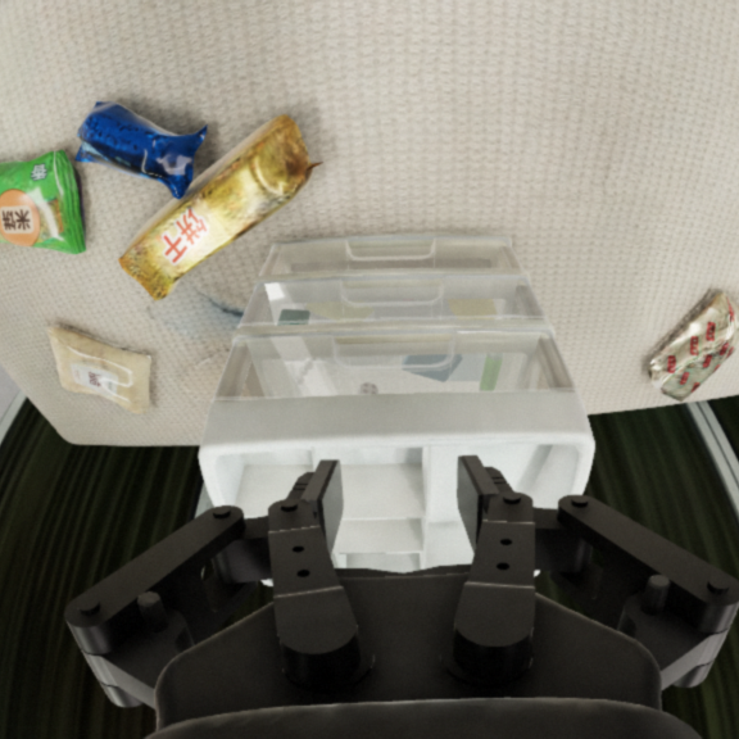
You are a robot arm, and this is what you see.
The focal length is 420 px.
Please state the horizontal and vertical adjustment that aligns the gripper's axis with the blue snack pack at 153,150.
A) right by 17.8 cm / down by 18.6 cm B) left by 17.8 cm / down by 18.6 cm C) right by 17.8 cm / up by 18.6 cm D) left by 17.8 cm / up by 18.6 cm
D
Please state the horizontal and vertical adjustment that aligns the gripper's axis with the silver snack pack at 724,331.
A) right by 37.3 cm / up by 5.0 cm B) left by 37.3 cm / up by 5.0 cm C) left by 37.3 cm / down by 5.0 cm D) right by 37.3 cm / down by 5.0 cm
A
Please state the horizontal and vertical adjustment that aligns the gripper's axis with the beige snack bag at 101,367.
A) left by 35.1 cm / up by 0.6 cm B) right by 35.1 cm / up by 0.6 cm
A
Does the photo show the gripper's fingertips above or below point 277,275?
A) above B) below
B
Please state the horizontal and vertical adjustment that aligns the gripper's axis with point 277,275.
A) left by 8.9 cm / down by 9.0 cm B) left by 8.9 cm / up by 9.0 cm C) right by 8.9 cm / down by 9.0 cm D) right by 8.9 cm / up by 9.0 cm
B
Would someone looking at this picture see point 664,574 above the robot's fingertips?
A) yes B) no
B
